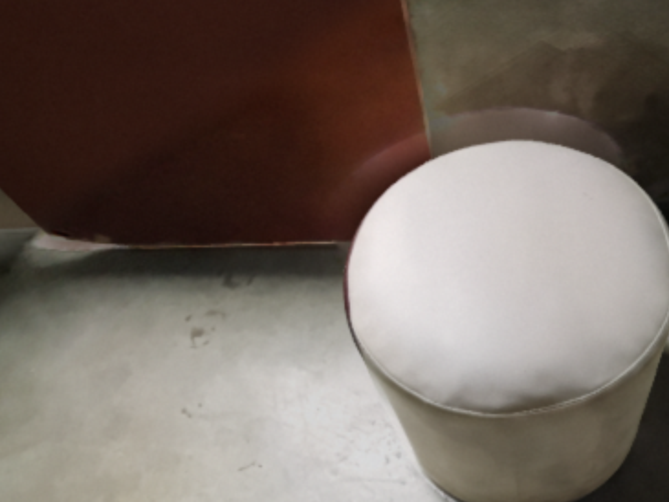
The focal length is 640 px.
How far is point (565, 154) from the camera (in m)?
0.89
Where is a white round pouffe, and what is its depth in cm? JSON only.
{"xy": [488, 242], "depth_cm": 81.0}
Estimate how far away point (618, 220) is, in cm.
80.5
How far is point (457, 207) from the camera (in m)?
0.85
